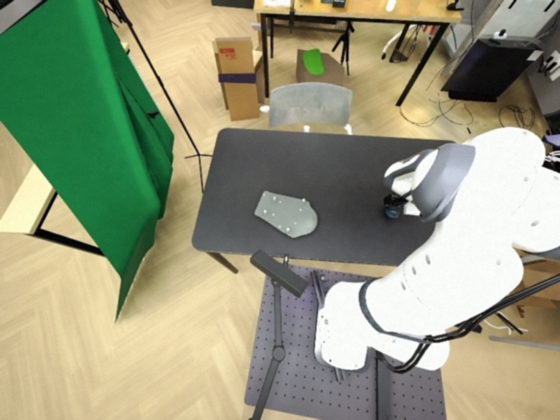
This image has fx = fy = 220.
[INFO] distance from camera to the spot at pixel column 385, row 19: 159.9 cm
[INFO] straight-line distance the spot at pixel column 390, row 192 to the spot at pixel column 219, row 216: 81.4 cm
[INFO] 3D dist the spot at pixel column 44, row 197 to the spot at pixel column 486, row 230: 157.9 cm
